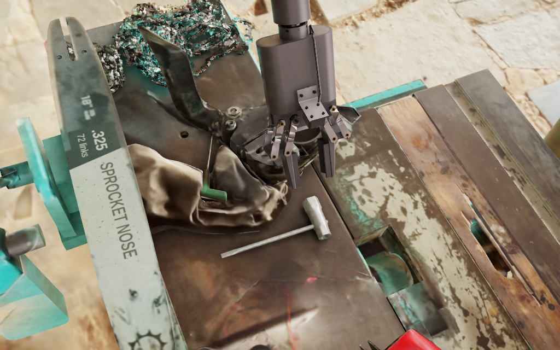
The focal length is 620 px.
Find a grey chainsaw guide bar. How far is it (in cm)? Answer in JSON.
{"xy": [135, 260], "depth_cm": 71.5}
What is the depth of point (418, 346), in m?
0.630
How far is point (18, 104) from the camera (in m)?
2.080
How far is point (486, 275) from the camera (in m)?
0.883
